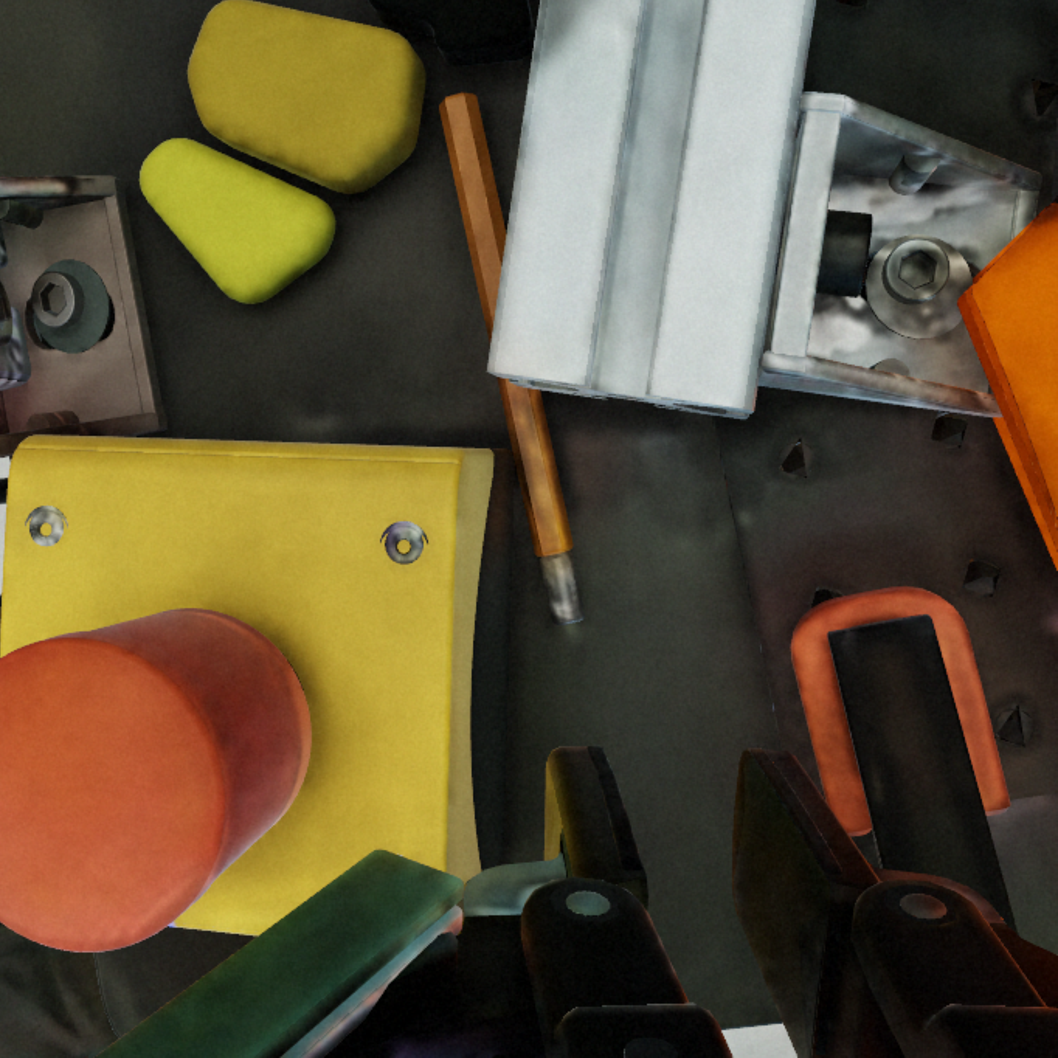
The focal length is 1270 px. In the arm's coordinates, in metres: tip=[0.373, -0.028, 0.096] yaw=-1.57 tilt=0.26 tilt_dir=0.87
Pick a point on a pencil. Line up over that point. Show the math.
Pencil: at (565, 602)
Going straight down, the gripper lands at: (675, 713)
Gap right in the image ≈ -0.021 m
Gap up in the image ≈ 0.020 m
Image right, in the arm's axes = (cos(yaw), sin(yaw)) = (cos(-1.57), sin(-1.57)) = (0.001, -1.000)
Image up, in the arm's axes = (-sin(yaw), cos(yaw)) = (1.000, 0.001)
Move = gap right × image right + gap up × image up = -0.021 × (0.001, -1.000) + 0.020 × (1.000, 0.001) = (0.020, 0.021) m
New position = tip + move = (0.373, -0.028) + (0.020, 0.021) = (0.393, -0.007) m
Length of the move = √(0.020² + 0.021²) = 0.029 m
Lined up to begin with (within 0.02 m)? 0.029 ≥ 0.02, so no
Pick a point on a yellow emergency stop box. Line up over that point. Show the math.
Yellow emergency stop box: at (356, 649)
Going straight down, the gripper lands at: (675, 713)
Gap right in the image ≈ -0.046 m
Gap up in the image ≈ 0.018 m
Image right, in the arm's axes = (cos(yaw), sin(yaw)) = (cos(-1.57), sin(-1.57)) = (0.001, -1.000)
Image up, in the arm's axes = (-sin(yaw), cos(yaw)) = (1.000, 0.001)
Move = gap right × image right + gap up × image up = -0.046 × (0.001, -1.000) + 0.018 × (1.000, 0.001) = (0.018, 0.046) m
New position = tip + move = (0.373, -0.028) + (0.018, 0.046) = (0.391, 0.018) m
Length of the move = √(0.018² + 0.046²) = 0.049 m
Lined up to begin with (within 0.02 m)? 0.049 ≥ 0.02, so no
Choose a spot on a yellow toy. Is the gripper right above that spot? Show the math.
Yellow toy: at (207, 190)
Going straight down, the gripper lands at: (675, 713)
Gap right in the image ≈ -0.091 m
Gap up in the image ≈ 0.094 m
Image right, in the arm's axes = (cos(yaw), sin(yaw)) = (cos(-1.57), sin(-1.57)) = (0.001, -1.000)
Image up, in the arm's axes = (-sin(yaw), cos(yaw)) = (1.000, 0.001)
Move = gap right × image right + gap up × image up = -0.091 × (0.001, -1.000) + 0.094 × (1.000, 0.001) = (0.094, 0.091) m
New position = tip + move = (0.373, -0.028) + (0.094, 0.091) = (0.467, 0.063) m
Length of the move = √(0.094² + 0.091²) = 0.131 m
Lined up (within 0.02 m)? 0.131 ≥ 0.02, so no
